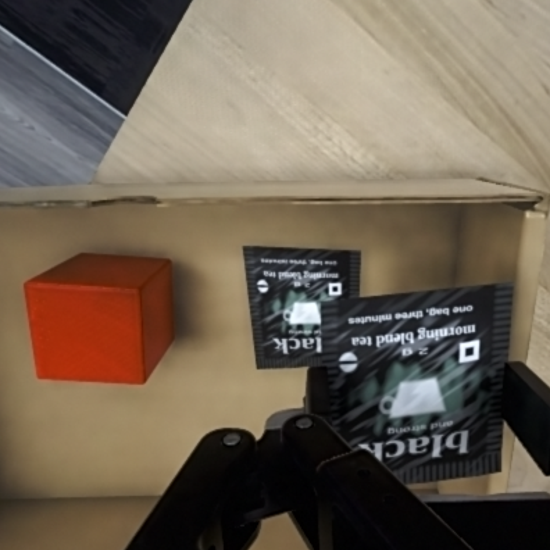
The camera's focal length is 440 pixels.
The red cube block at (x=90, y=325) appears at a camera distance of 0.22 m.
The z-distance from the camera to the spot at pixel (x=9, y=268) is 0.27 m.
In camera coordinates, the spot at pixel (x=547, y=0) has a depth of 0.20 m.
The camera depth at the spot at pixel (x=490, y=247) is 0.19 m.
Out of the spot at pixel (x=35, y=481) and the spot at pixel (x=402, y=25), closest to the camera is the spot at pixel (x=402, y=25).
From the red cube block at (x=90, y=325) to the spot at pixel (x=547, y=0) it is 0.27 m.
The spot at pixel (x=374, y=431) sits 0.16 m from the camera.
In this image, the depth of the spot at pixel (x=42, y=486) is roughly 0.32 m.
